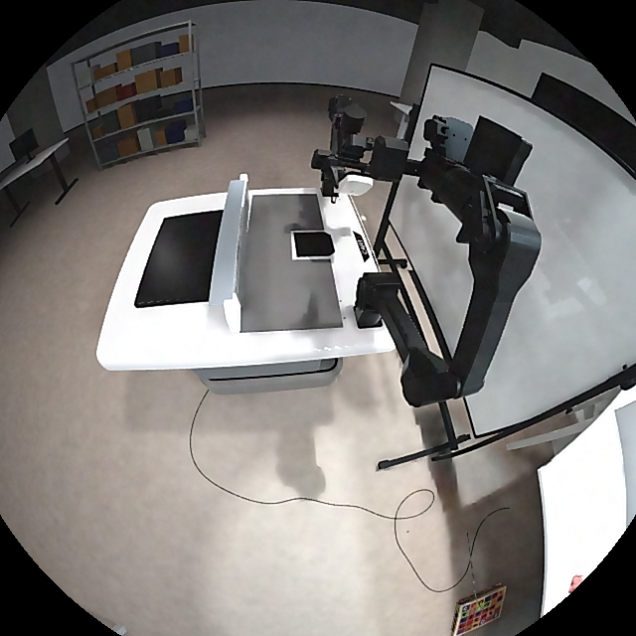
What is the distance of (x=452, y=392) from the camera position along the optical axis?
0.278 metres

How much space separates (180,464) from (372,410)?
3.289ft

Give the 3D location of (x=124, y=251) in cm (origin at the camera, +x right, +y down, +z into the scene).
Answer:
(-154.5, -52.8, 160.9)

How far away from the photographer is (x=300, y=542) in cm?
86.3

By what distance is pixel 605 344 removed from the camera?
296 millimetres

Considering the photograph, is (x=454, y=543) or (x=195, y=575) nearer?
(x=195, y=575)

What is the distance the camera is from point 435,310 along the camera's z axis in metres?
1.014

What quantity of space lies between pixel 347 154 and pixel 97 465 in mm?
1765

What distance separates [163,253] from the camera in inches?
26.02

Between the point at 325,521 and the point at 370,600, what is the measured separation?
555 millimetres

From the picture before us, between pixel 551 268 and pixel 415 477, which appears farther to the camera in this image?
pixel 415 477

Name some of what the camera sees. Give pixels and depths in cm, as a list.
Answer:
- grey mat (305,300): 63.8 cm
- whiteboard eraser (354,180): 48.4 cm

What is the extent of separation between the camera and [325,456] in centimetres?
109.9

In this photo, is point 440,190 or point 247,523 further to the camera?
point 247,523

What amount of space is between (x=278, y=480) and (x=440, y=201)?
1209 millimetres

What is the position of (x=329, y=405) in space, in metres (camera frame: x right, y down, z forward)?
(0.057, 0.438, 1.233)

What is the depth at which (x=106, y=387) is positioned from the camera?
1.095m

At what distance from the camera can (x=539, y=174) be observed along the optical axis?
0.403 metres
